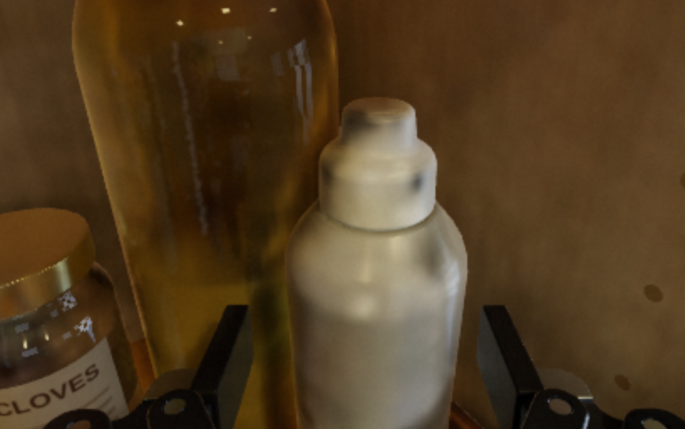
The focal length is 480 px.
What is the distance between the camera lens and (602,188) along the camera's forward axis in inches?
4.90

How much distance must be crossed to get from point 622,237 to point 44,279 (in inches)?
7.16

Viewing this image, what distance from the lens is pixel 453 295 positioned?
13.7cm

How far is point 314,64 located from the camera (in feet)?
0.535

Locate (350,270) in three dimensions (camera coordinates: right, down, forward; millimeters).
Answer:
(2, 14, 129)

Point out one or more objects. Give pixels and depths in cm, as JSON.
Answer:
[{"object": "white capped bottle", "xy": [389, 396], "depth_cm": 14.5}]

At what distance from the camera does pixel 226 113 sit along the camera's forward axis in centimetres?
15.1

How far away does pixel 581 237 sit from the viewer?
134 millimetres

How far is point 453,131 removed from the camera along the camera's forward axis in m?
0.164

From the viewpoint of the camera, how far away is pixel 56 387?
0.186 m

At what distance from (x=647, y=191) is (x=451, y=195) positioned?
69 mm

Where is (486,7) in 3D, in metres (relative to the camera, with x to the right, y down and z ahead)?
(0.043, -0.061, 0.137)

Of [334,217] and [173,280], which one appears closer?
[334,217]

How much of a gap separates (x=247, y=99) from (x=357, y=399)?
0.097 metres

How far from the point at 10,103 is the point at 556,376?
0.258 m

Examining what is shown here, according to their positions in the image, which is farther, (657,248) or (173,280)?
(173,280)

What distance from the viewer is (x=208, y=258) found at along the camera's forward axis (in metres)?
0.177

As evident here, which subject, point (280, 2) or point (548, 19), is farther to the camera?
point (280, 2)
